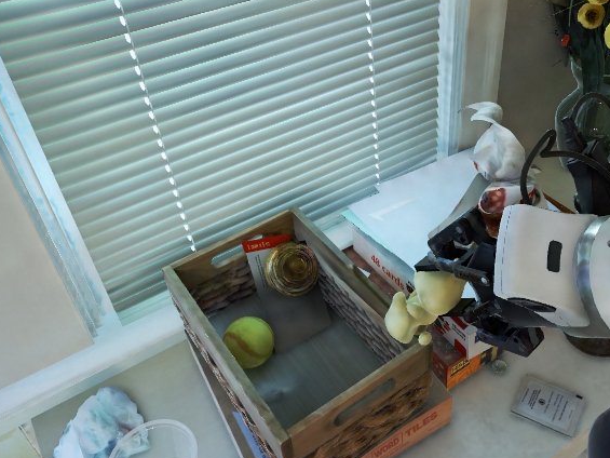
Prompt: Depth of the white wipe packet located at (559, 403) minus depth of the pale yellow toy animal located at (402, 323)? [millimetres]
Response: 181 mm

Prompt: What's the as-the-crow-flies distance from the white wipe packet located at (559, 403) to the pale yellow toy animal located at (402, 323)? [millimetres]
Response: 328 mm

Prompt: Give me the range from the camera to the spot at (513, 223). [millimetres]
Response: 393 mm

Prompt: What is the distance between the camera and the carded pack located at (290, 301)? [millimetres]
Response: 826 mm

Prompt: How much deeper does the spot at (423, 179) sit in the image than the spot at (560, 301)? [millimetres]
Response: 589 mm

Prompt: Please report the distance between the lens and the spot at (411, 201). [millimetres]
Response: 940 mm

